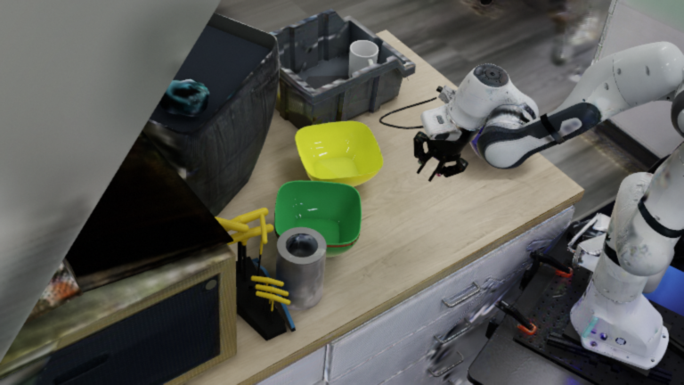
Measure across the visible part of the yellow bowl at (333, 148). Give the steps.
Real span ≈ 19.7 cm
Edge pixels: (301, 161), (379, 148)
Span in the image = √((379 − 301)² + (161 − 148)²) = 79 px
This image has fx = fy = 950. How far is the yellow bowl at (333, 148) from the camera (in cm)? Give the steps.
Depth = focal length × real span / span in the image = 950 × 19.7 / 79 = 236.9 cm
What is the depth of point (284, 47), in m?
2.566
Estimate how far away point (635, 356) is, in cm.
212.1
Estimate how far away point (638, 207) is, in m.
1.883
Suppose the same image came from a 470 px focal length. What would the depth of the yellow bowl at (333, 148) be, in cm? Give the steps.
Depth = focal length × real span / span in the image = 470 × 19.7 / 79 = 117.2 cm
